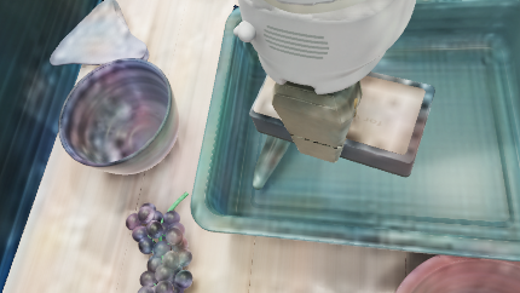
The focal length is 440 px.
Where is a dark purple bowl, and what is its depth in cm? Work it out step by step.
Position in the image: (131, 115)
Opposite edges: (59, 116), (178, 116)
Size in the image = 178 - 59 = 119 px
Real size ~ 14.1 cm
Depth = focal length * real size / size in the image = 440 * 14.1 / 119 = 52.1 cm
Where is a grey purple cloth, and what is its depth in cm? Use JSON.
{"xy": [92, 46], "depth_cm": 66.4}
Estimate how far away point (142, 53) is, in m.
0.633
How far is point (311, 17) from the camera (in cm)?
18.6
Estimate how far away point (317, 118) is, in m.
0.257
